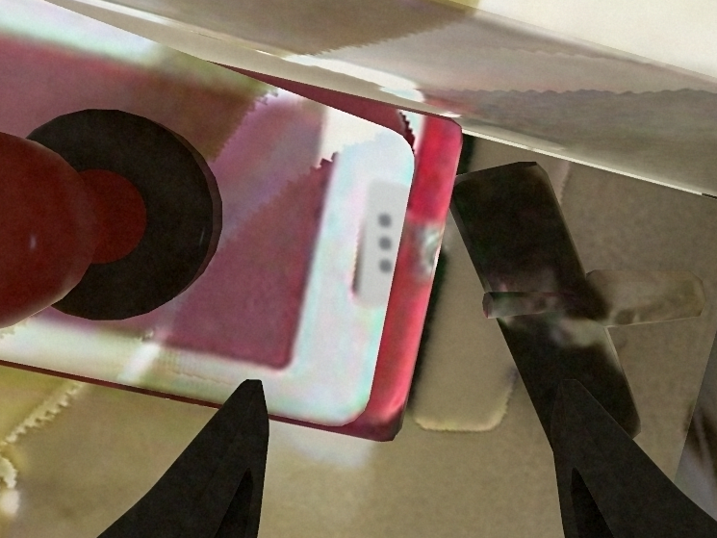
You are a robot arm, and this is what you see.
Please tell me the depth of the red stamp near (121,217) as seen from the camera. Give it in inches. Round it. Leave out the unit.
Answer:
5
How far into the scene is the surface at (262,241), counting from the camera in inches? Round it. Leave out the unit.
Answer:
6
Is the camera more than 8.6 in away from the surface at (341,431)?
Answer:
Nope
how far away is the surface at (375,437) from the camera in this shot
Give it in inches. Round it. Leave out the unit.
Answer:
7
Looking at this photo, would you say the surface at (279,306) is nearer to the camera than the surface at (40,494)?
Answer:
Yep
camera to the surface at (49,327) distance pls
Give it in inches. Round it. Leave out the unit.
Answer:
6
